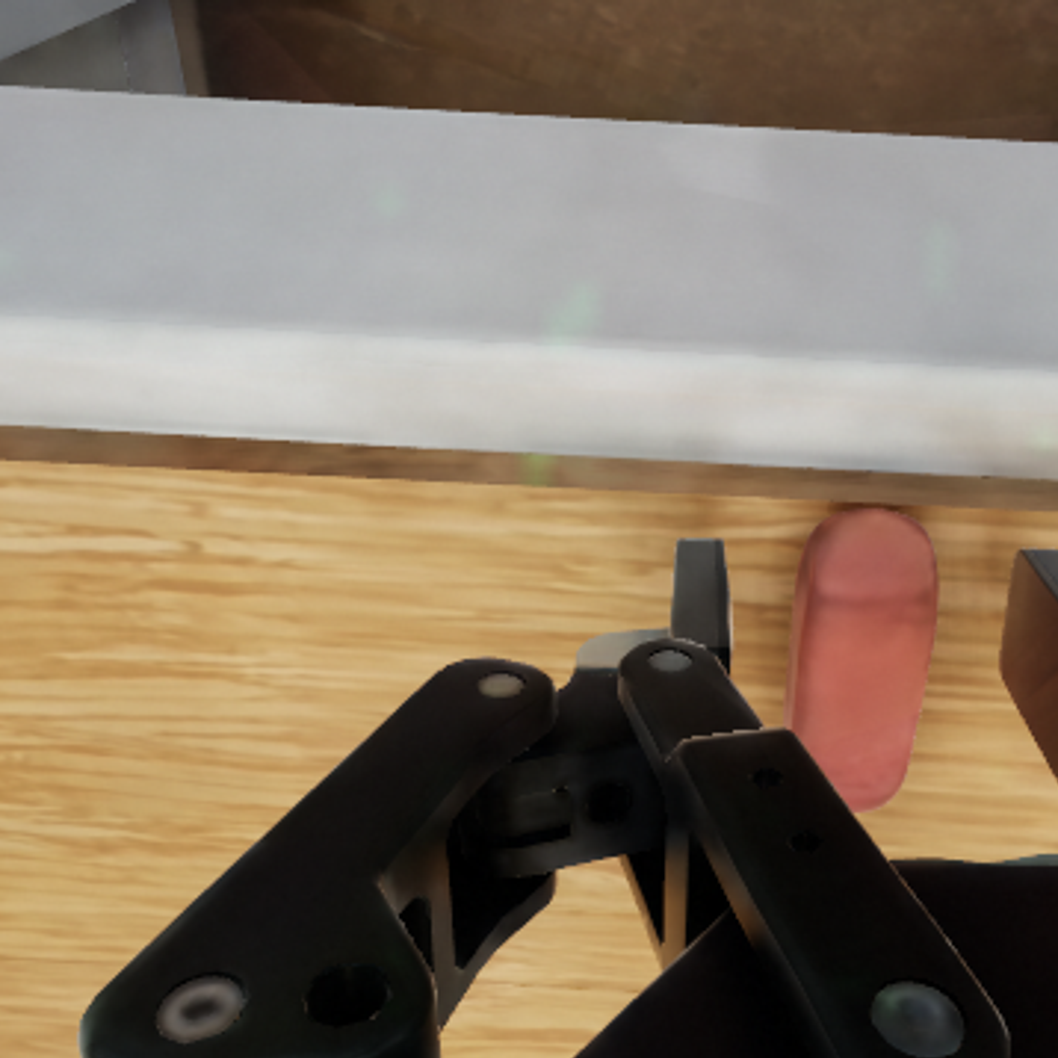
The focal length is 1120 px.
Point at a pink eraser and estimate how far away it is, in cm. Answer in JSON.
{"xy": [891, 610], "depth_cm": 17.3}
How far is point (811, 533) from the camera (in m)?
0.178
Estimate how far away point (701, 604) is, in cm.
14.5
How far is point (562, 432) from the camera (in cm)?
17.9
